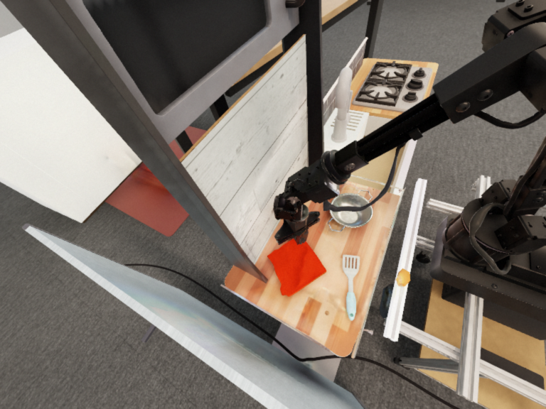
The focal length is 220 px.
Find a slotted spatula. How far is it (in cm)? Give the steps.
Position in the image: (350, 307)
Endpoints: (351, 255), (351, 320)
Span in pixels = 320 − 255 = 65 px
Actual span ≈ 12.2 cm
Distance = focal length × actual span / span in pixels = 220 × 12.2 / 65 = 41.3 cm
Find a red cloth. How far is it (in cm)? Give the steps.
Position in the image: (290, 255)
Endpoints: (280, 247), (306, 286)
Span in pixels = √((306 − 280)² + (286 − 247)²) = 47 px
Actual span ≈ 10.2 cm
Distance = focal length × actual span / span in pixels = 220 × 10.2 / 47 = 47.7 cm
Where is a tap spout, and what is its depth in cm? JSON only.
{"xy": [340, 98], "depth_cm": 50.1}
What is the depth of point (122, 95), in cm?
14.2
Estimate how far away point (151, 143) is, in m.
0.183
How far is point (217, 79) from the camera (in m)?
0.243
